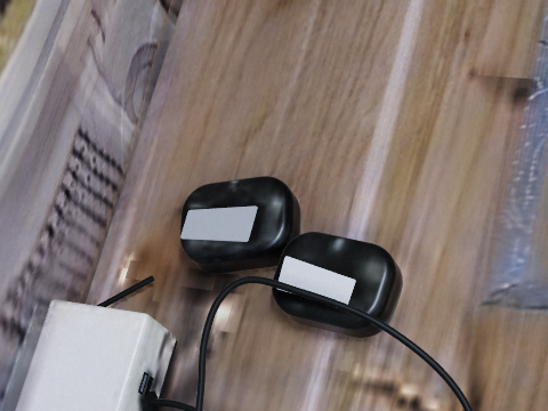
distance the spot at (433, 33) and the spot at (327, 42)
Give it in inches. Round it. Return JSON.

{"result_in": 3}

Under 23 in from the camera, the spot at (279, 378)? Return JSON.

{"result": false}

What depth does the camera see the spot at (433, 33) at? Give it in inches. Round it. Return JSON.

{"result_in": 38}

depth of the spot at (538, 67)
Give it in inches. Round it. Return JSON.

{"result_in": 37}

